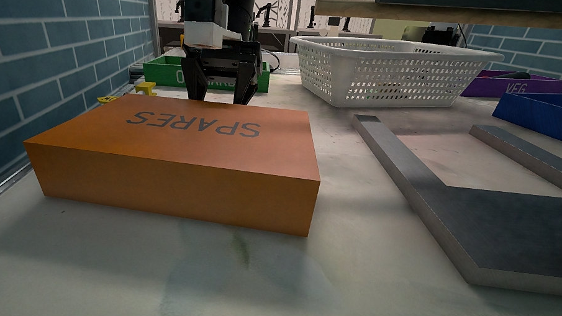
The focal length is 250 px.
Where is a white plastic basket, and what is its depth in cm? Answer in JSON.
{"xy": [336, 81], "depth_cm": 44.6}
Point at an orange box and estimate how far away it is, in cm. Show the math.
Pixel: (191, 137)
Edge pixels: (43, 132), (319, 176)
Apparent size = √((319 − 43)² + (176 − 132)²) = 279 px
Real size ≈ 22.1 cm
Distance = focal length × real size ÷ apparent size = 250 × 22.1 ÷ 279 = 19.8 cm
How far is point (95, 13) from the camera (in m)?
0.503
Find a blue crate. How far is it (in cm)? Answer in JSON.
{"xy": [513, 105], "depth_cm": 44.3}
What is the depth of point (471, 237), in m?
0.174
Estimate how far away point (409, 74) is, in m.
0.443
